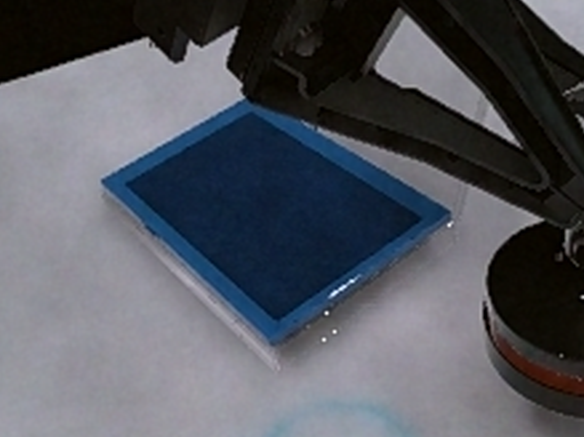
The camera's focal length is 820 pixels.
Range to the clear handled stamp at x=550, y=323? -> Close to 194 mm.
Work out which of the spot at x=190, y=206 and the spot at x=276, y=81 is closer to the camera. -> The closer one is the spot at x=276, y=81.
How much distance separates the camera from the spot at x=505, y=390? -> 254 mm.
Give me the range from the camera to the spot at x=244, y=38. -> 181 mm, roughly.
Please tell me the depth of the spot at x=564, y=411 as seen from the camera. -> Maybe 200 mm.
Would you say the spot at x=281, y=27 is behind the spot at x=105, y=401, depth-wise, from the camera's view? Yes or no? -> No
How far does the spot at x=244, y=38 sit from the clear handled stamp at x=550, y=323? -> The distance is about 98 mm.
